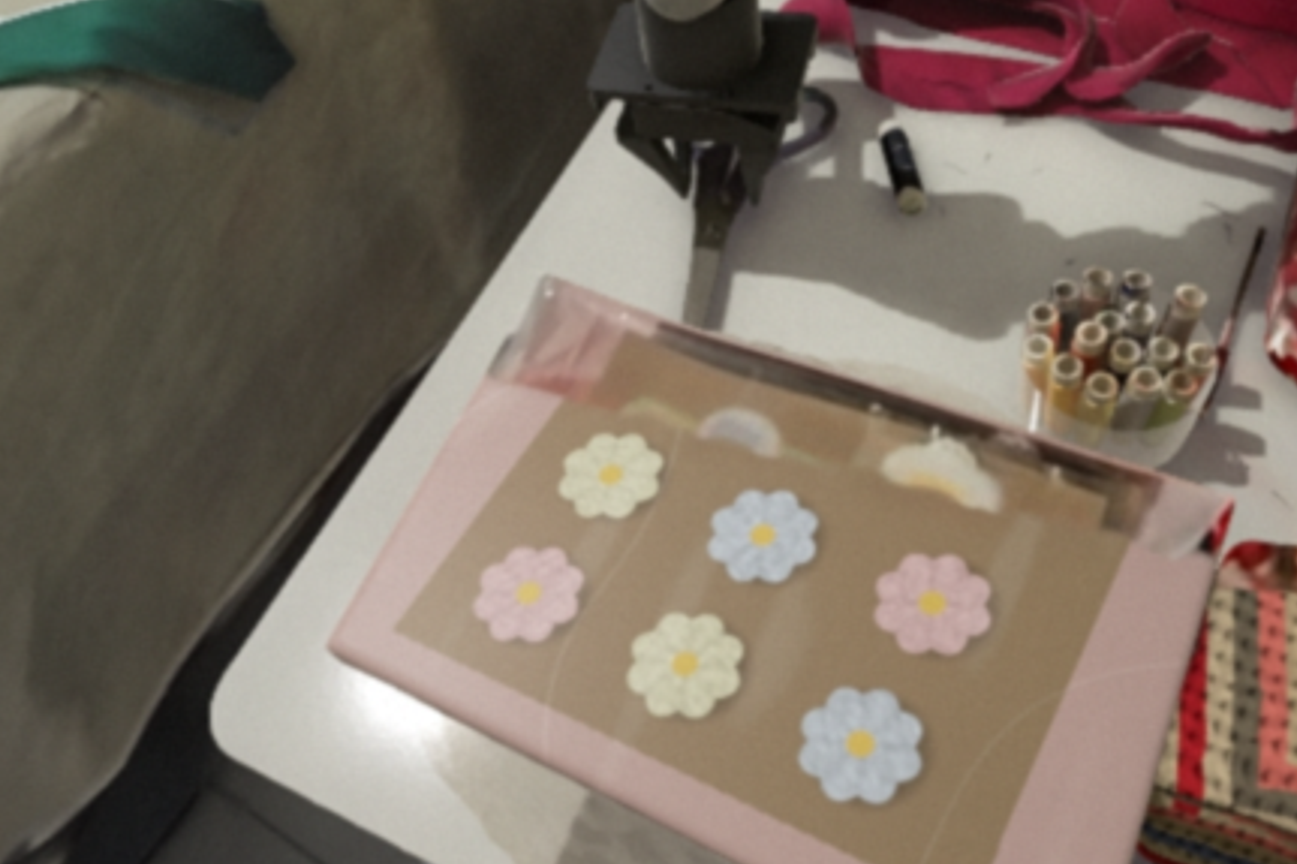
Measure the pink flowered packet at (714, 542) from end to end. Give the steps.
True size ≈ 25.3 cm
Opposite edges: (462, 412), (1158, 771)
Apparent size = √((1158 - 462)² + (771 - 412)²) = 783 px
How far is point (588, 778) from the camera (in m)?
0.35
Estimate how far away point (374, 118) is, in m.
1.01
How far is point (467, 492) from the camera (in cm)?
41.7
